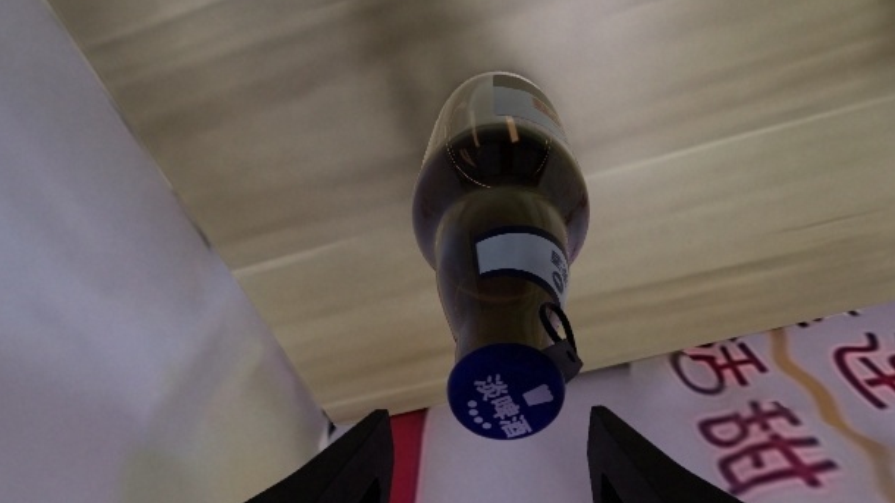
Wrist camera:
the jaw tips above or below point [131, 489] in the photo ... above
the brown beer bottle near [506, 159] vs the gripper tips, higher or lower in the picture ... higher
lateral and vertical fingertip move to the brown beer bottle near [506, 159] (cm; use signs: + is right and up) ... (1, 4)
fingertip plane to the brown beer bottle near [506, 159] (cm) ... 9
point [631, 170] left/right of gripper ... right
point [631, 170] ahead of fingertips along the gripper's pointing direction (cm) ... 23
